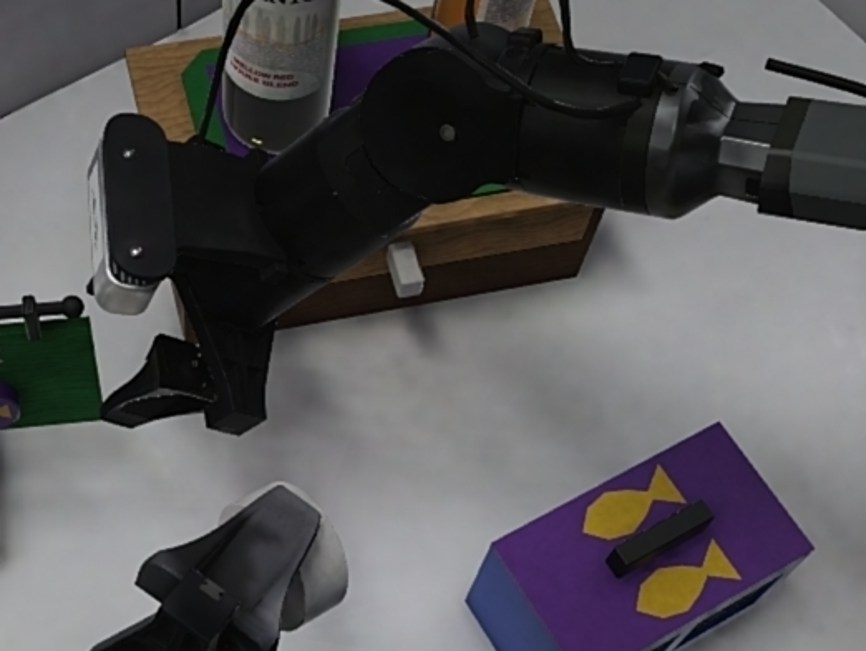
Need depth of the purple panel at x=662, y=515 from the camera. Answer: 744 millimeters.
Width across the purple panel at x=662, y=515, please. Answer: 84 millimeters.
